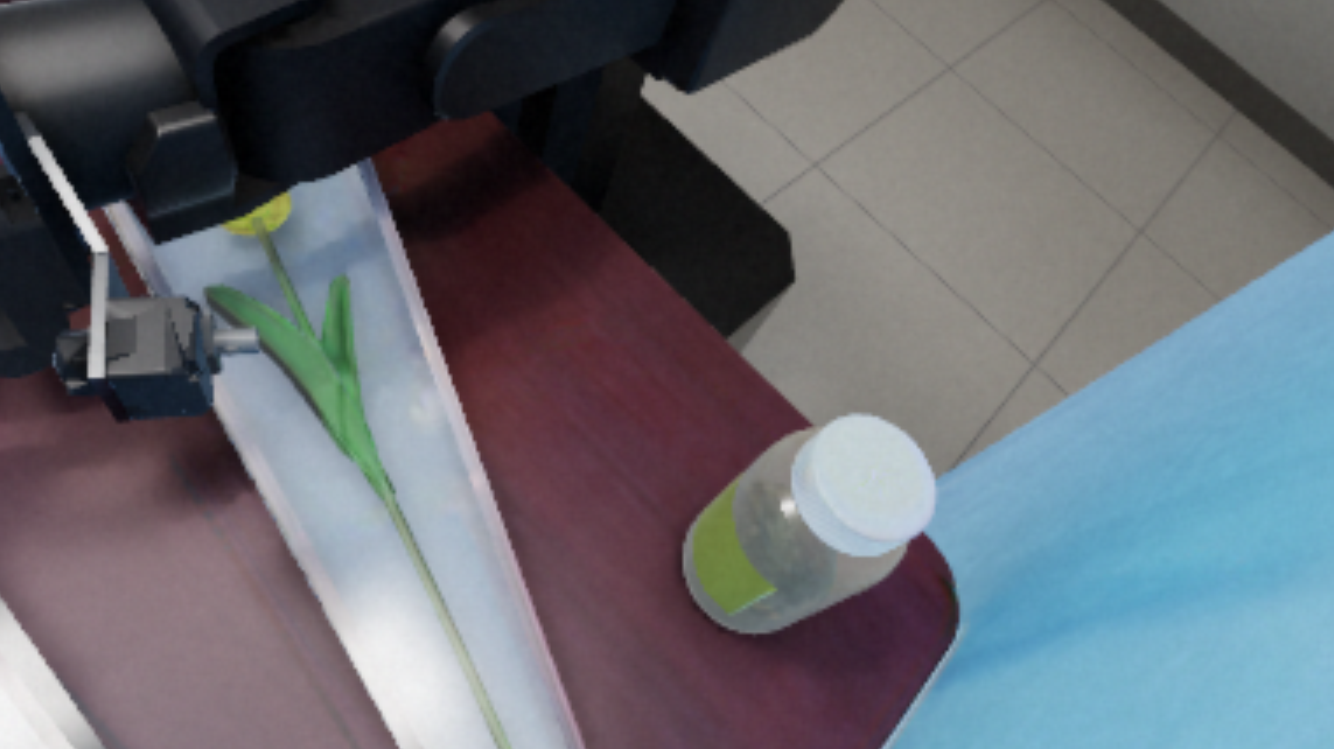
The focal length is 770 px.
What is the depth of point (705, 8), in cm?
36.1
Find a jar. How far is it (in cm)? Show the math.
Pixel: (726, 551)
Opposite edges: (734, 483), (829, 604)
Span in pixels = √((829 − 734)² + (604 − 483)²) = 154 px
True span ≈ 5.6 cm
Distance from the camera = focal length × true span / span in pixels = 770 × 5.6 / 154 = 28.0 cm
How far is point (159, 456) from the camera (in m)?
0.31
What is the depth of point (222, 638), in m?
0.29
